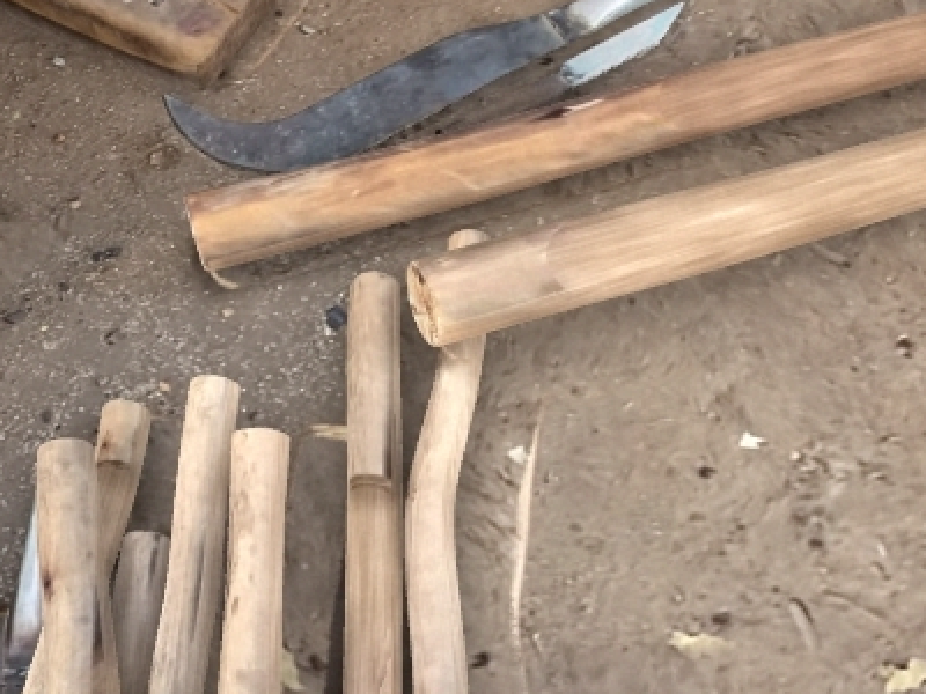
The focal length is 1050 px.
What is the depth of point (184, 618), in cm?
69.8
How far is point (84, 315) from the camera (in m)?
0.885
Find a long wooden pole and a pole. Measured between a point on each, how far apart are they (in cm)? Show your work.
Long wooden pole: pixel (772, 75), depth ≈ 96.7 cm
Pole: pixel (651, 244), depth ≈ 82.4 cm
Difference across the image ≈ 22.7 cm
Depth difference = 96.7 - 82.4 = 14.3 cm
Total distance = sqrt(difference across the image^2 + depth difference^2) = sqrt(22.7^2 + 14.3^2) = 26.8 cm
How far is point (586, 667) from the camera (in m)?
0.803
